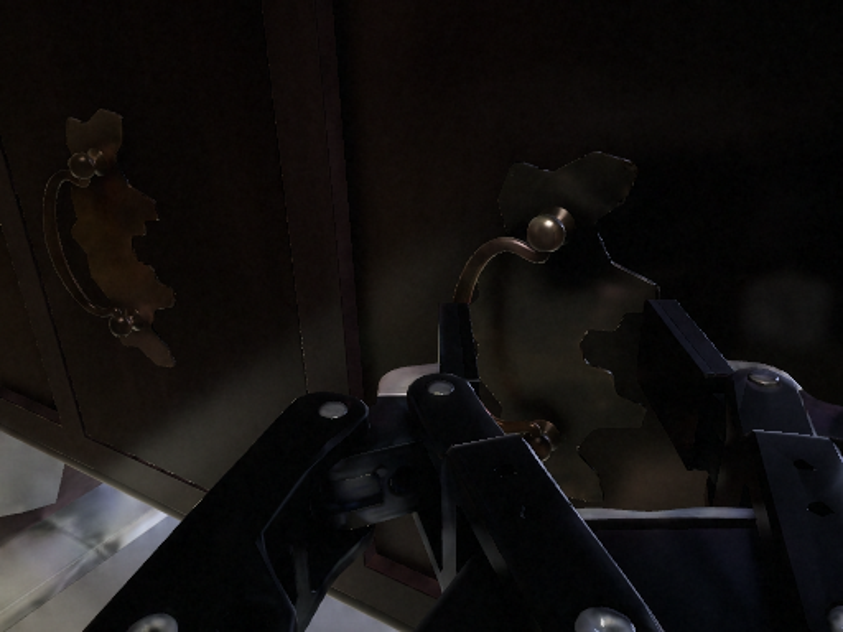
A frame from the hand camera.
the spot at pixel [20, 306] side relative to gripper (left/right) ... left
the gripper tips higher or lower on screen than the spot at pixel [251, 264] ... lower
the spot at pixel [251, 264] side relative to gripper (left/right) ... left
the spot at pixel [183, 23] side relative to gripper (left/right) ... left
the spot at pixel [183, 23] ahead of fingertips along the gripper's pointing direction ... 7 centimetres
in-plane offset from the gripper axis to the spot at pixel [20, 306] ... 22 centimetres to the left, then 6 centimetres down
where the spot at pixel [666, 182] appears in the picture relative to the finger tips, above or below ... above
